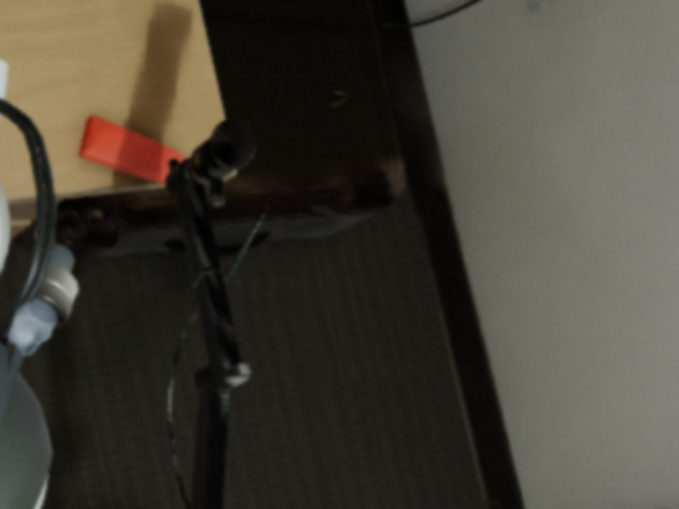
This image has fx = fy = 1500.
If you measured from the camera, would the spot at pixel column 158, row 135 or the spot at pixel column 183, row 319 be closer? spot at pixel column 158, row 135
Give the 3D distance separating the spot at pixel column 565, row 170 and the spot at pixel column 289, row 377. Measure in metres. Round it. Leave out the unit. 0.5
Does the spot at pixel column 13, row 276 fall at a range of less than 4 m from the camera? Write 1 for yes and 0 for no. 1
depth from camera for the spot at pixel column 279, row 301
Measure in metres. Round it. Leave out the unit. 2.4
